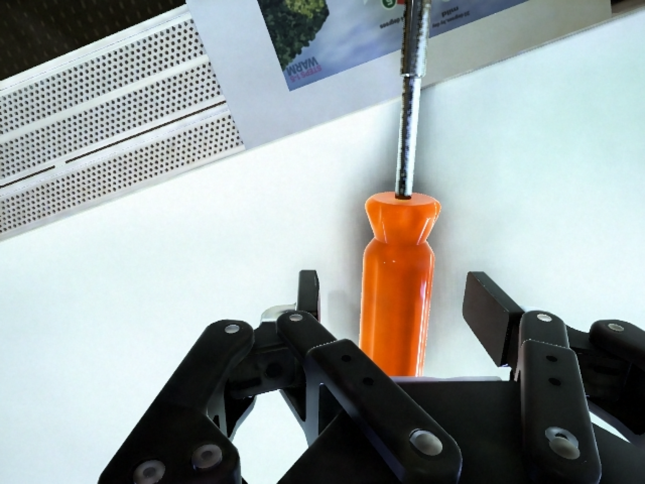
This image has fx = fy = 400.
Depth to the orange screwdriver at (402, 349), please. Measure in cm. Answer in JSON.
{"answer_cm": 17.0}
Estimate how far from the lens the spot at pixel (446, 12) is. Measure in cm. Answer in JSON.
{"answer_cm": 29.9}
is the spot at pixel (233, 9) more distant from the lens than the spot at pixel (554, 455)
Answer in JSON.
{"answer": true}
Is the spot at pixel (203, 300) less than 40 cm out from the lens? Answer in JSON.
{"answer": true}
